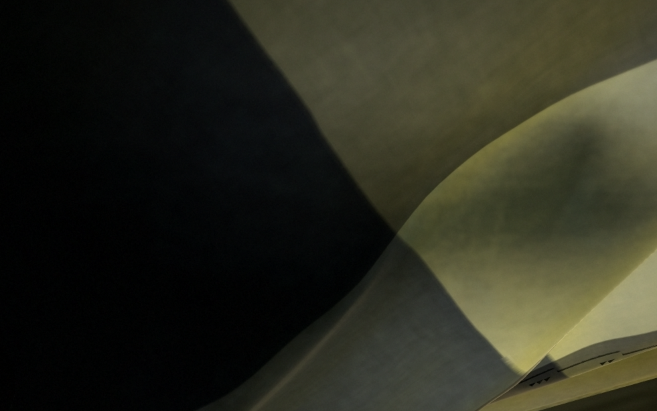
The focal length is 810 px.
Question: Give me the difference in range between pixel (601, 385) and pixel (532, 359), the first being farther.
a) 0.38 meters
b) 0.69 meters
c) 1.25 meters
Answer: c) 1.25 meters

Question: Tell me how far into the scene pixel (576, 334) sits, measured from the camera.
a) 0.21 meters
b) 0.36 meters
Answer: a) 0.21 meters

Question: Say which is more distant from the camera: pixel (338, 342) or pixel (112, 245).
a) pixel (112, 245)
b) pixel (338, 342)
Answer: b) pixel (338, 342)

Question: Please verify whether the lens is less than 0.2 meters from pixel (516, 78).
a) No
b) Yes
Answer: b) Yes

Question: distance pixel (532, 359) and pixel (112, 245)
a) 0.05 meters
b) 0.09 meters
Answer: b) 0.09 meters

